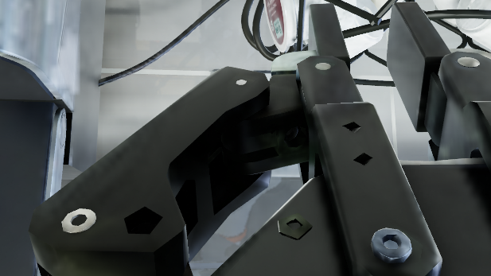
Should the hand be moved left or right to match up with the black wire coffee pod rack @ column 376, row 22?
right

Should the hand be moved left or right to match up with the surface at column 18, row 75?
left

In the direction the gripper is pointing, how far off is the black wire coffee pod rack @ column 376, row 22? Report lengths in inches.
3.4 in

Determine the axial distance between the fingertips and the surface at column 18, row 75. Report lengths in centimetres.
6.4 cm

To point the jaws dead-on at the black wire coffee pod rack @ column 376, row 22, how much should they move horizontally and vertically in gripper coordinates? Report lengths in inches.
1.0 in to the right / 1.4 in down

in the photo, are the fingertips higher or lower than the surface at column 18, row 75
higher

